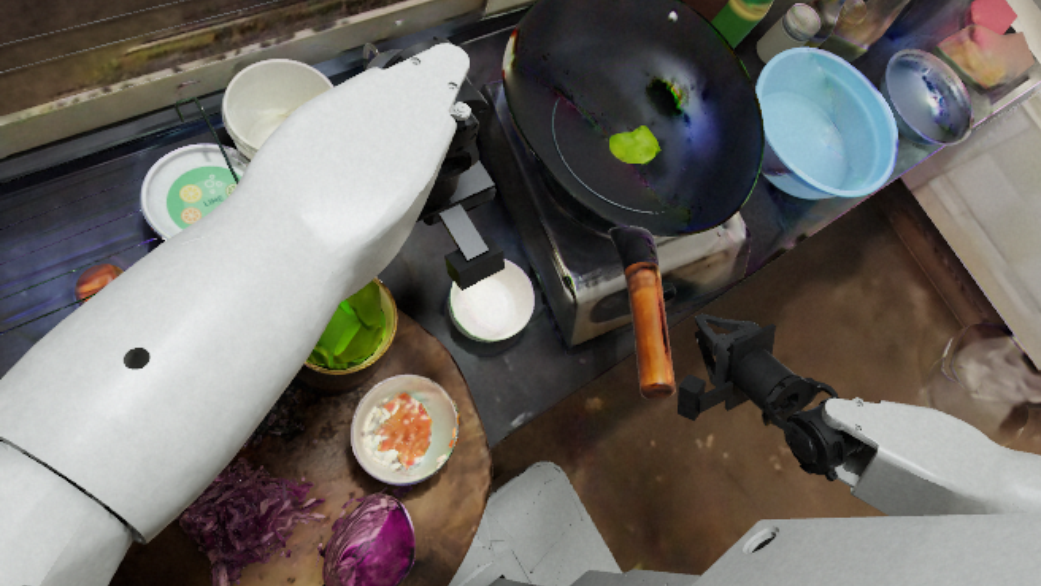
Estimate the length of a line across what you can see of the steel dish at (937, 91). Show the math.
True size ≈ 21.3 cm
Edges: (904, 49), (948, 145)
Apparent size = sqrt((948 - 904)^2 + (145 - 49)^2) = 106 px
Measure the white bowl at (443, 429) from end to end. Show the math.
True size ≈ 11.1 cm
Edges: (366, 392), (442, 468)
Apparent size = sqrt((442 - 366)^2 + (468 - 392)^2) = 107 px
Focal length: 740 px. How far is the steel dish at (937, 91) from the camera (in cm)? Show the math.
Depth = focal length * true size / apparent size = 740 * 21.3 / 106 = 148.7 cm
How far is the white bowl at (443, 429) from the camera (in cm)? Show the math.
Depth = focal length * true size / apparent size = 740 * 11.1 / 107 = 76.8 cm
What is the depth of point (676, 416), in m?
1.84
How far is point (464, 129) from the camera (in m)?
0.53
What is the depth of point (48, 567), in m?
0.29
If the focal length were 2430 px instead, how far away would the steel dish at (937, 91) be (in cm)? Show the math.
Depth = focal length * true size / apparent size = 2430 * 21.3 / 106 = 488.3 cm
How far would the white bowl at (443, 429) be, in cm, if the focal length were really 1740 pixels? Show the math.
Depth = focal length * true size / apparent size = 1740 * 11.1 / 107 = 180.5 cm
